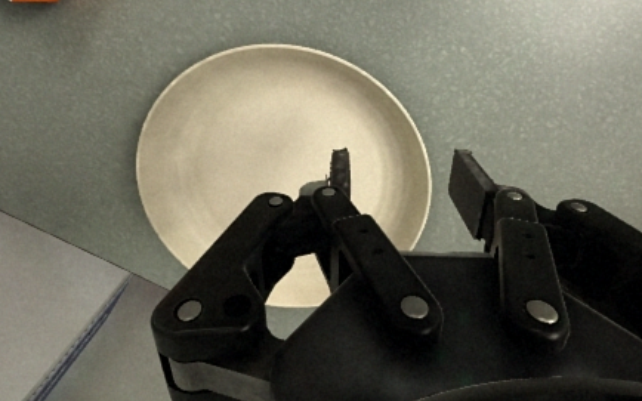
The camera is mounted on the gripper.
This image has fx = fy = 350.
What distance separates the spot at pixel (339, 145) from the camera? Answer in centimetres. Leave out the unit. Answer: 30.6
What's the camera's distance to the spot at pixel (340, 372)? Answer in centimetres. Leave out the unit. Answer: 7.3
How far from the spot at pixel (549, 338) is the spot at pixel (511, 197)? Answer in centimetres. Leave out the unit. Answer: 6.1
Please report the distance between the lens and the spot at pixel (377, 349). Answer in centimetres. Leave out the unit. Answer: 7.7
Where along the depth axis is the spot at pixel (190, 2), counting from the camera? Answer in centimetres. Leave out the unit. Answer: 26.1
Which object has the greater depth, the spot at pixel (232, 89) or the spot at pixel (511, 197)? Answer: spot at pixel (232, 89)
Where along the depth axis is the spot at pixel (549, 338), counting from the camera? Answer in centimetres. Leave out the unit. Answer: 7.2
